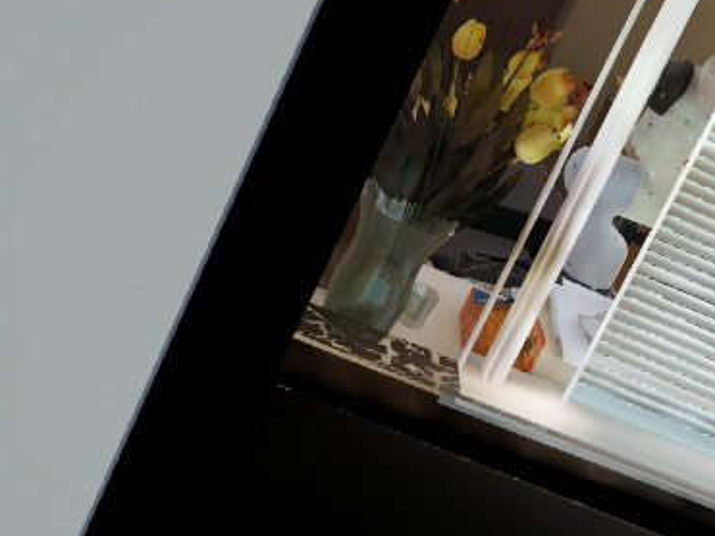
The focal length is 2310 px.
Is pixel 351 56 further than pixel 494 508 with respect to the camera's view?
No

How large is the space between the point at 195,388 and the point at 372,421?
30.4 cm

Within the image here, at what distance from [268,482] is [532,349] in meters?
0.434

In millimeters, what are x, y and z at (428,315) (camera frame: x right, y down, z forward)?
(110, 73, 3561)

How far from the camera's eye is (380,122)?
3.010 m

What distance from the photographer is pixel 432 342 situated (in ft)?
11.403

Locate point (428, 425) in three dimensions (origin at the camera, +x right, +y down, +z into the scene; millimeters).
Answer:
(103, 227, 3338)

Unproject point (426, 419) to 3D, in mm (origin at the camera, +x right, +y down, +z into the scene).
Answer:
(100, 218, 3334)

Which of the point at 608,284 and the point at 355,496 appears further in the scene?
the point at 608,284

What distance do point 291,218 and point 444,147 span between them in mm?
365

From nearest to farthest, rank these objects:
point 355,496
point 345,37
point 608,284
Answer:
point 345,37 → point 355,496 → point 608,284

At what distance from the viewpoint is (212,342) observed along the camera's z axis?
3136 millimetres

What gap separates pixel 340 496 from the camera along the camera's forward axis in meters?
3.380

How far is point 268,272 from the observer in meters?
3.095

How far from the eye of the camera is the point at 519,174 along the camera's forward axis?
126.38 inches

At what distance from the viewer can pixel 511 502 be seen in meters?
3.383

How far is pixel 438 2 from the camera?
2.946 metres

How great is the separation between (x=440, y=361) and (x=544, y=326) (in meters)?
0.237

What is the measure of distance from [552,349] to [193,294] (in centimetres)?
57.3

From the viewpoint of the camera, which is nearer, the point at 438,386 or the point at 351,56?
the point at 351,56

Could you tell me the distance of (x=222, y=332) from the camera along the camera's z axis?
3130 mm

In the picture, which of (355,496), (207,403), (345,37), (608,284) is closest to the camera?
(345,37)

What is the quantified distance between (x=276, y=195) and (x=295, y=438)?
0.451 metres
